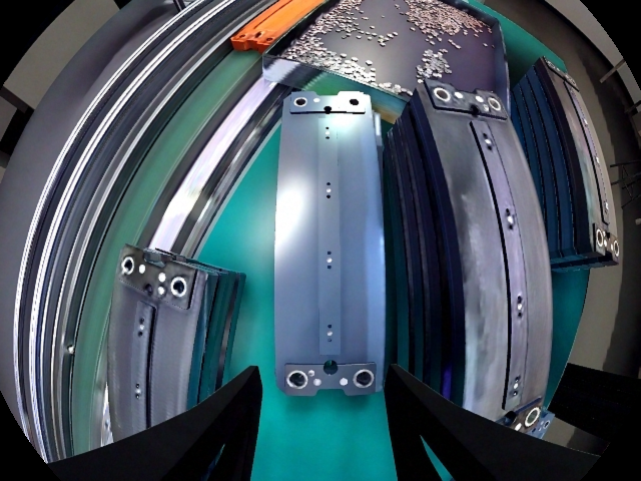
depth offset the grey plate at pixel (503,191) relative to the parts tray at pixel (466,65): -3 in
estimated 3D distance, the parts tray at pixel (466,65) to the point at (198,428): 11 in
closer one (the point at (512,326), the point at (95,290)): The point at (512,326)
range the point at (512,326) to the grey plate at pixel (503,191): 2 in
